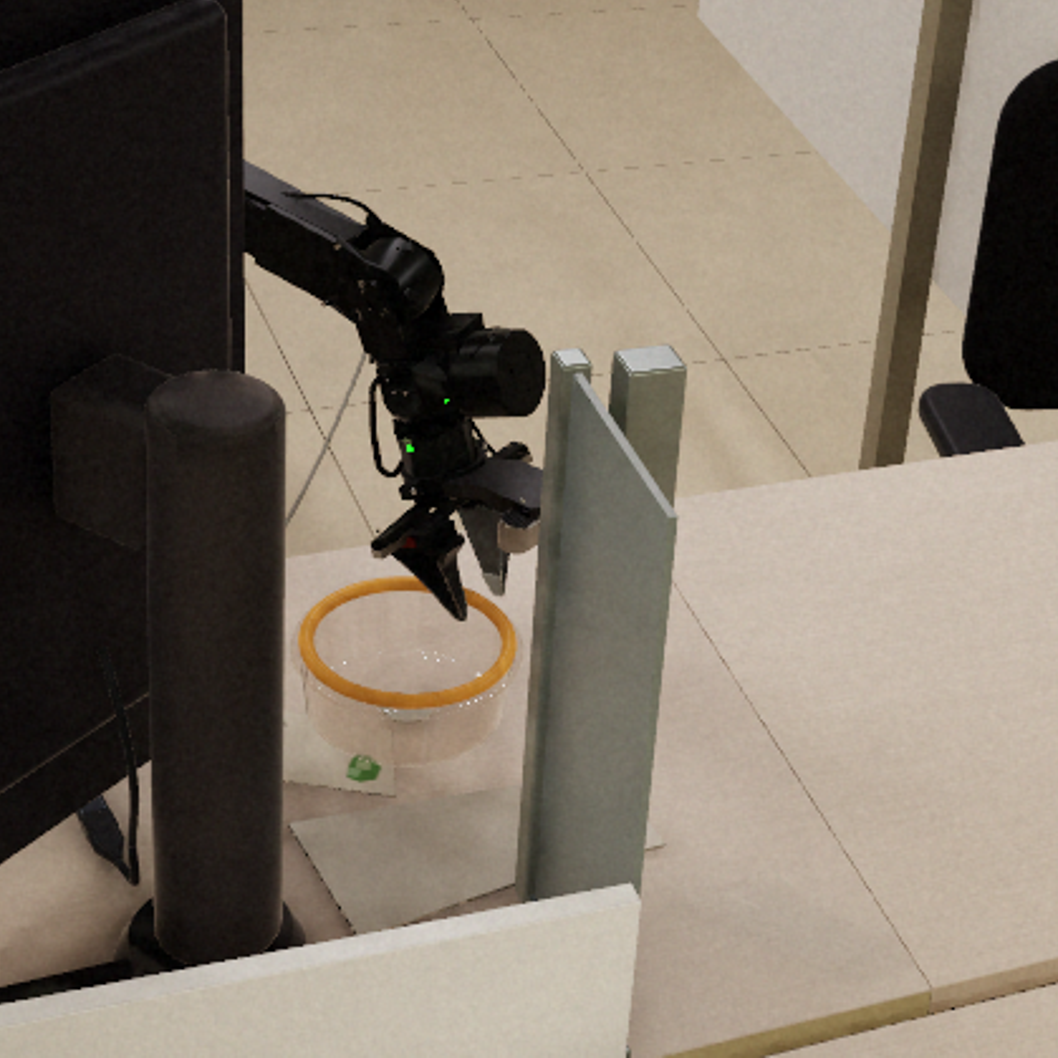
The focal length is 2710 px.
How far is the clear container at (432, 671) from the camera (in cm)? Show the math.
True size ≈ 15.7 cm
Edges: (295, 671), (520, 671)
Size in the image = 520 - 295 = 225 px
Distance from the camera = focal length · true size / size in the image = 2710 · 15.7 / 225 = 189.1 cm
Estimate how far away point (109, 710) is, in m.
1.71
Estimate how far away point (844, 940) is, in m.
1.83
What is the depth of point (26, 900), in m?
1.76
